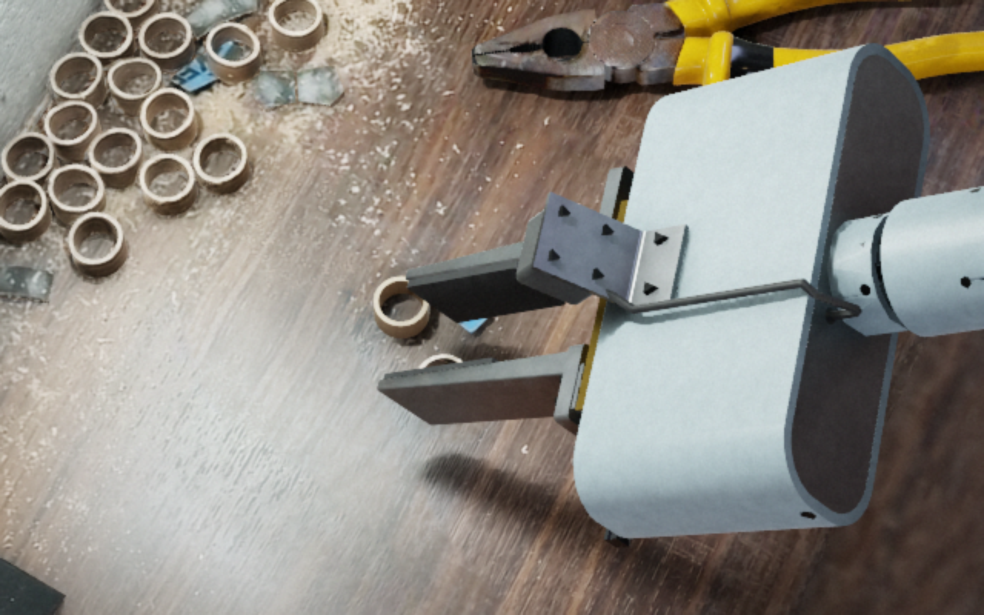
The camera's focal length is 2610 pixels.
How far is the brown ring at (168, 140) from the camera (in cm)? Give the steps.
Physical size ≈ 2.4 cm
Edges: (161, 89), (175, 150)
Size in the image = √((175 − 161)² + (150 − 89)²) = 63 px
Distance from the camera = focal length × physical size / size in the image = 2610 × 2.4 / 63 = 99.4 cm
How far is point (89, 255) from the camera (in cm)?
97.5
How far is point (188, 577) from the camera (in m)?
0.921
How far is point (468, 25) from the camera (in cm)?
101.8
